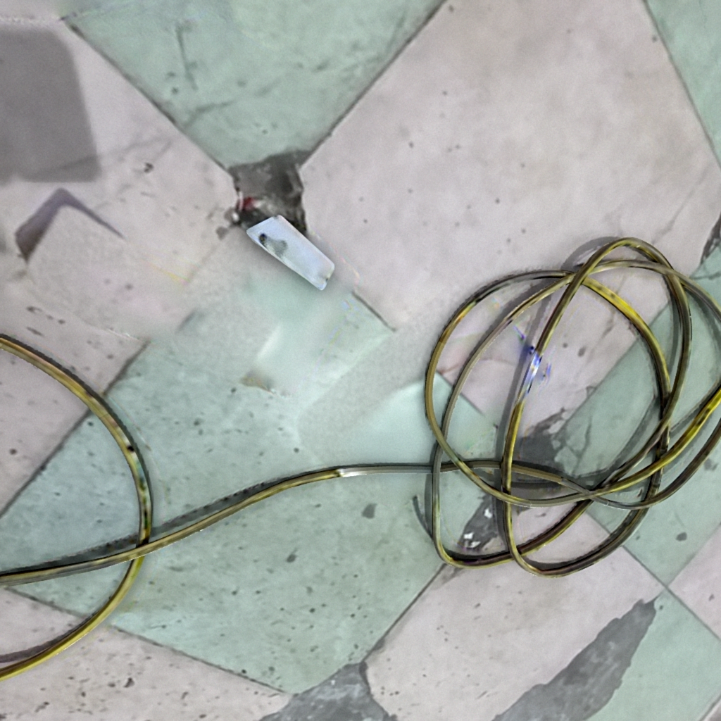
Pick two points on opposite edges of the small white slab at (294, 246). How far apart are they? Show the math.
Real size: about 2.0 cm
Edges: (283, 262), (303, 235)
Size in pixels = sqrt((303 - 283)^2 + (262 - 235)^2) = 34 px
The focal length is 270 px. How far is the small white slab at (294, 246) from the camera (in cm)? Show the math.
Depth = focal length * real size / size in pixels = 270 * 2.0 / 34 = 15.9 cm
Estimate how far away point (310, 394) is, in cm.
19.9
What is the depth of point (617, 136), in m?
0.214
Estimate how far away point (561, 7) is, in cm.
18.9
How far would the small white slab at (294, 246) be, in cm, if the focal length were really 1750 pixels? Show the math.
Depth = focal length * real size / size in pixels = 1750 * 2.0 / 34 = 102.9 cm
